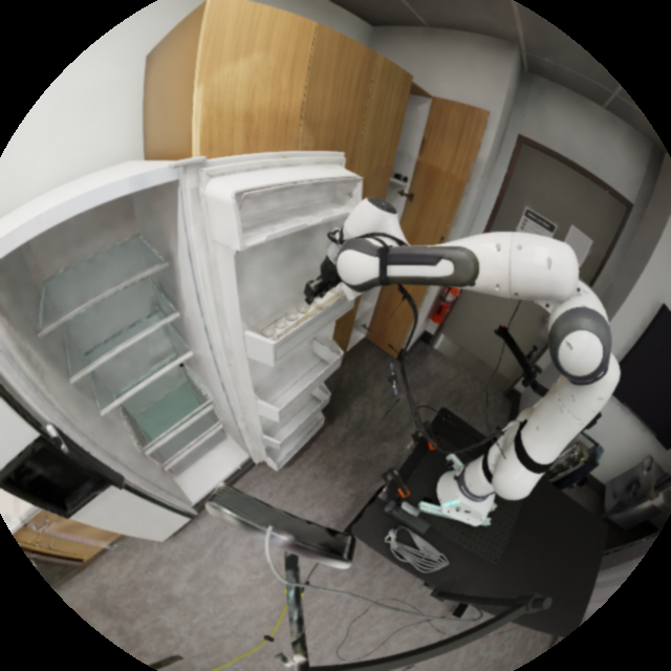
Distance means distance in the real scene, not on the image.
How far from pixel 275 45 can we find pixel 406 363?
2448 mm

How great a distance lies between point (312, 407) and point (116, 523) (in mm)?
1145

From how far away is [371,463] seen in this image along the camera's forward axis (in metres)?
1.684

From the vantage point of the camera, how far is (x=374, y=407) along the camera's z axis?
2.032 m

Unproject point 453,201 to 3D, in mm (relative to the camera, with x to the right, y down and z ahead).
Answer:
(738, -836, 1376)

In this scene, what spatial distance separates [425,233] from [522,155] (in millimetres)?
1032

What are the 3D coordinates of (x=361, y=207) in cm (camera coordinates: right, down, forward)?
(5.2, -25.8, 48.2)

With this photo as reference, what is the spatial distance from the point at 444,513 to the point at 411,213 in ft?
5.592

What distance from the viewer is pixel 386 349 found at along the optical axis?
2.396 metres

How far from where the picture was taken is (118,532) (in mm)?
611

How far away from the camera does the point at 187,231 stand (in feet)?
1.571

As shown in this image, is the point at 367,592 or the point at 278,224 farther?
the point at 367,592

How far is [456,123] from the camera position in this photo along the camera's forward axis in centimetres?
107.4

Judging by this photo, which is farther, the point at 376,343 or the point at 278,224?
the point at 376,343

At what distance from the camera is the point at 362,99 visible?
716 mm

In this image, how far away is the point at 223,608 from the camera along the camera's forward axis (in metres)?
0.810

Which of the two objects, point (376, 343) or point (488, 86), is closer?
point (488, 86)
